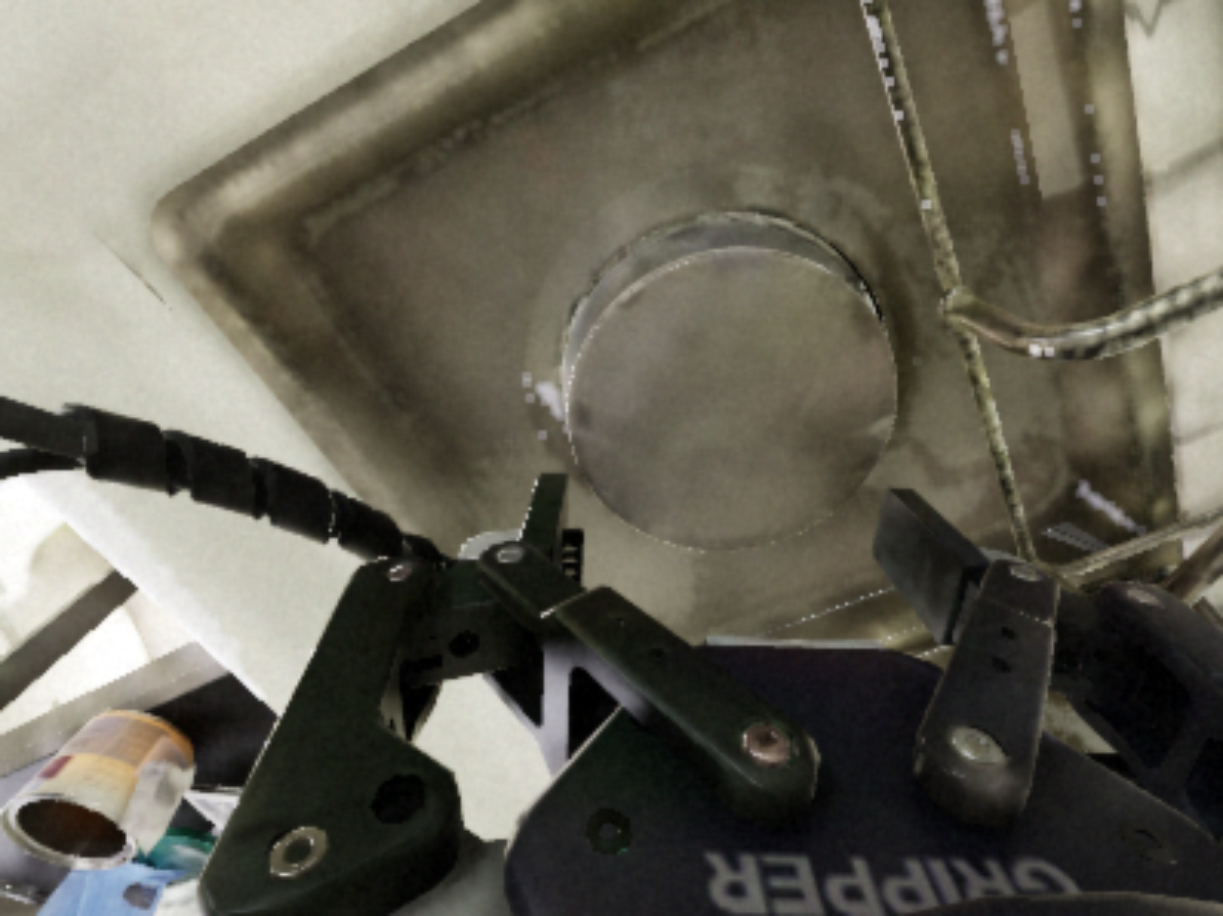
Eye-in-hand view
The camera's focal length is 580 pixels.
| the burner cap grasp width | 8.5 cm. |
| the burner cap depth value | 15.3 cm. |
